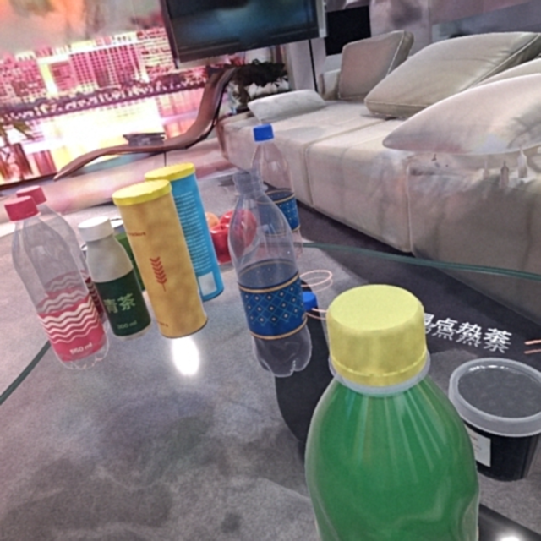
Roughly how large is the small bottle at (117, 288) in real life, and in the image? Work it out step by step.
Actual size ≈ 17.2 cm
Endpoints: (93, 218), (135, 338)
Size in the image = √((135 - 93)² + (338 - 218)²) = 127 px
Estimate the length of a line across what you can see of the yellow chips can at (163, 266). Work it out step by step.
Actual size ≈ 6.7 cm
Endpoints: (140, 274), (190, 259)
Size in the image = √((190 - 140)² + (274 - 259)²) = 52 px
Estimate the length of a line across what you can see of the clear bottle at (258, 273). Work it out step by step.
Actual size ≈ 6.2 cm
Endpoints: (236, 278), (298, 266)
Size in the image = √((298 - 236)² + (278 - 266)²) = 63 px
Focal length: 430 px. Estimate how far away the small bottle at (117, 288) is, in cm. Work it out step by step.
Depth = focal length × actual size / size in the image = 430 × 17.2 / 127 = 58.2 cm
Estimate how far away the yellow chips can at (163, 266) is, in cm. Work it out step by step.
Depth = focal length × actual size / size in the image = 430 × 6.7 / 52 = 55.4 cm
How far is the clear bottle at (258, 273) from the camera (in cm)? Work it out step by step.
Depth = focal length × actual size / size in the image = 430 × 6.2 / 63 = 42.3 cm
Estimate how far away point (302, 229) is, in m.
1.93
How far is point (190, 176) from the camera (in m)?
0.60
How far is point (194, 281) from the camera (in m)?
0.58
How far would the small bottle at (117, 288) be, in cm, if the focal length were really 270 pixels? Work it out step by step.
Depth = focal length × actual size / size in the image = 270 × 17.2 / 127 = 36.6 cm
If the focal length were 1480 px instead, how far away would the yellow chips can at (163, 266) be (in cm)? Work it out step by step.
Depth = focal length × actual size / size in the image = 1480 × 6.7 / 52 = 190.7 cm
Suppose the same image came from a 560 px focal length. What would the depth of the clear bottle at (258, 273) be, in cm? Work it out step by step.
Depth = focal length × actual size / size in the image = 560 × 6.2 / 63 = 55.1 cm
